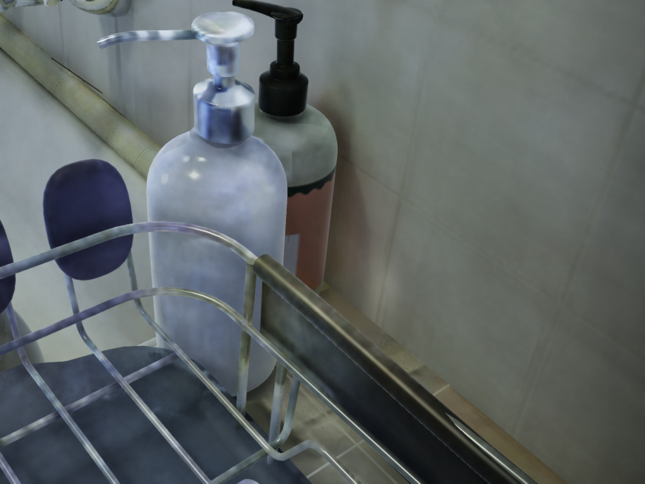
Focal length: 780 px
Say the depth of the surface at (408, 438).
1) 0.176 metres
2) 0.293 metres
2
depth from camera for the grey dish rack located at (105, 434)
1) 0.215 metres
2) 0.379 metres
2
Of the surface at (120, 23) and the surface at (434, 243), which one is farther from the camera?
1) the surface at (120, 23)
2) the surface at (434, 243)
1
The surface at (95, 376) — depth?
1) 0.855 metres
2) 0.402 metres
2
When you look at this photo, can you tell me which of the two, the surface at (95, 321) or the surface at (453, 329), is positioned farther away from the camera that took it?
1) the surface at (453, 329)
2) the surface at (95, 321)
2
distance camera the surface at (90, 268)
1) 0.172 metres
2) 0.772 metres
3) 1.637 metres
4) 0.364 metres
4
